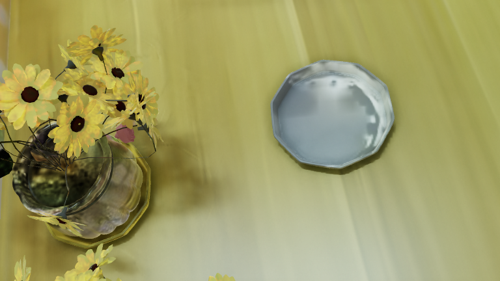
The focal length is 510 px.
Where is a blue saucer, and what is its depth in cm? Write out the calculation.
Position in the image: (337, 105)
Edge pixels: (275, 138), (387, 89)
Size in the image = √((387 − 275)² + (138 − 89)²) = 122 px
True size ≈ 11.1 cm
Distance from the camera = focal length × true size ÷ size in the image = 510 × 11.1 ÷ 122 = 46.4 cm
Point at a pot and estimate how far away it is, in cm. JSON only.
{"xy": [88, 184], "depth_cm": 40.9}
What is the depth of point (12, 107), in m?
0.311
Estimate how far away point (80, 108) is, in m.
0.317
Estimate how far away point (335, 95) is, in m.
0.477
